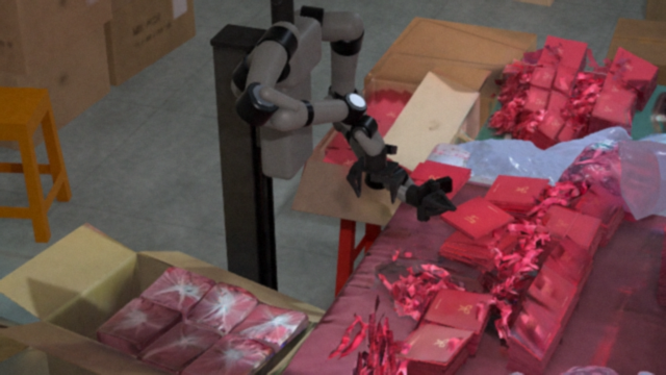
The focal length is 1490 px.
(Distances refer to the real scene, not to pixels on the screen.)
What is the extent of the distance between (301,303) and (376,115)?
3.319ft

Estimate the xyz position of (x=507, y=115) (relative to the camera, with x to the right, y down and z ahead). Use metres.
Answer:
(0.575, -0.238, 4.925)

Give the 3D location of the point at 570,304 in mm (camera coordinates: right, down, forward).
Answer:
(569, 280, 3573)

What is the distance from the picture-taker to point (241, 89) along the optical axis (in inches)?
147.94

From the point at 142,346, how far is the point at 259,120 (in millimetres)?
659

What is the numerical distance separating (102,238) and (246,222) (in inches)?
15.63

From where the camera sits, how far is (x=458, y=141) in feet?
15.361

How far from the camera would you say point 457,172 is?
4.164 meters

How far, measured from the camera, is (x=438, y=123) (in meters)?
4.648

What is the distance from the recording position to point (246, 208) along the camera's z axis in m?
4.132

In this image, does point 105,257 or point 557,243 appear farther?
point 105,257

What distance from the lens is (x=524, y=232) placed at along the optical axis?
385.1cm

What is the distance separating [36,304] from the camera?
3.850m

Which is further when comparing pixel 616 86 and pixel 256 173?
pixel 616 86

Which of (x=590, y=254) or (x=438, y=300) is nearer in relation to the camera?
(x=438, y=300)

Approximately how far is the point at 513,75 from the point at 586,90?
29.9cm

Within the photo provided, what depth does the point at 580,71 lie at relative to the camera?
5220 mm
